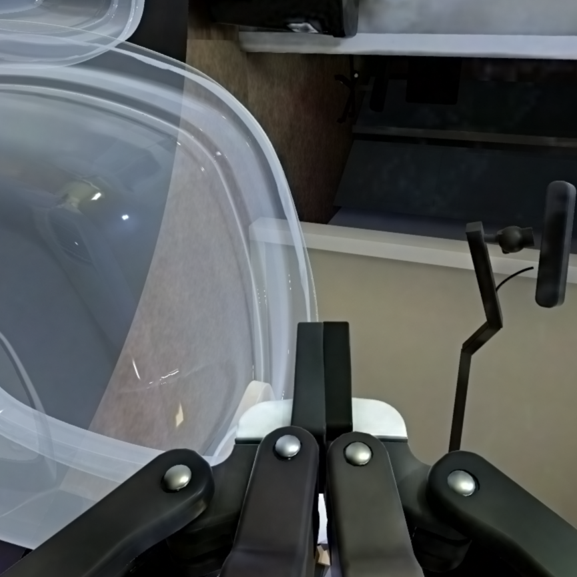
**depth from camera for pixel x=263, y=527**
8.2 centimetres, roughly.

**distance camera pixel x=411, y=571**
7.2 centimetres, roughly.

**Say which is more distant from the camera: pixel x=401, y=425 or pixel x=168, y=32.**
I think pixel x=168, y=32.

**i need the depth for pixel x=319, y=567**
Depth: 89.5 centimetres.

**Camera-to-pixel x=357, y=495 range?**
Depth: 8.6 centimetres.

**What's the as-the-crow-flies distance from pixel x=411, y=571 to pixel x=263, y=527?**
Best guess: 2.4 centimetres.

